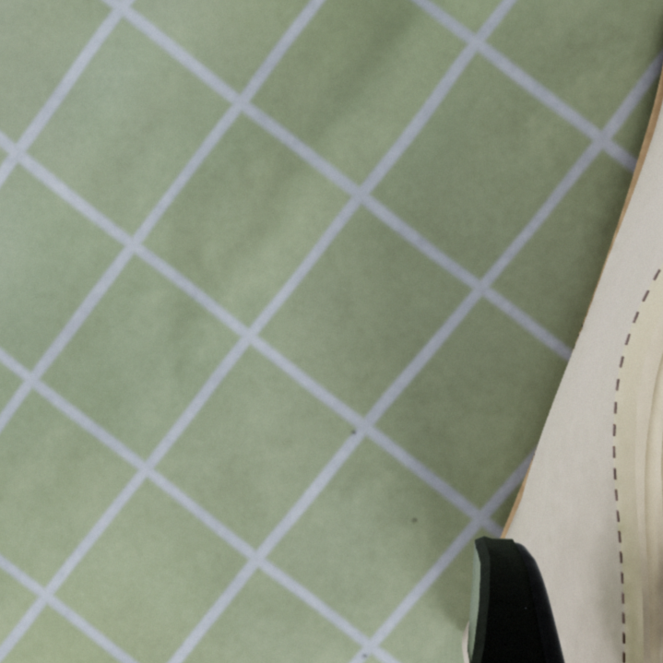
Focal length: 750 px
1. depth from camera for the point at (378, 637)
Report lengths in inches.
About 8.1 inches
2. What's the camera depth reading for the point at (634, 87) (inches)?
About 7.5 inches
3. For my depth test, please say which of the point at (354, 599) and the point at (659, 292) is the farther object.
The point at (354, 599)
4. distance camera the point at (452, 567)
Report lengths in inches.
About 8.0 inches
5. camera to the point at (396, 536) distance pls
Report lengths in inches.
About 8.0 inches
